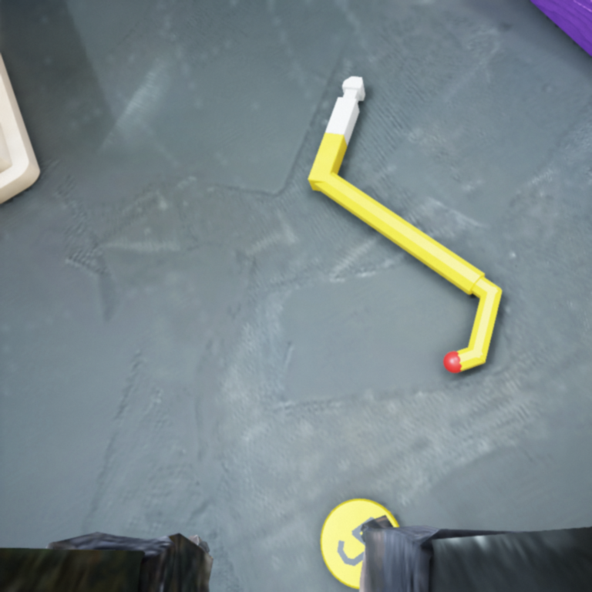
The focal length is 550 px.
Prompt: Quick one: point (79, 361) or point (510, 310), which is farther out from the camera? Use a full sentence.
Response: Of point (510, 310) and point (79, 361), the one sitting further away is point (79, 361).

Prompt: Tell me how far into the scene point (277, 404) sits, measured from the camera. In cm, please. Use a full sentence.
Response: The camera's distance to point (277, 404) comes out to 19.3 cm.

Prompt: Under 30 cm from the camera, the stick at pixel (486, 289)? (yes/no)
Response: Yes.

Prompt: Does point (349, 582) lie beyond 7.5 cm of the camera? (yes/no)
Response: Yes.

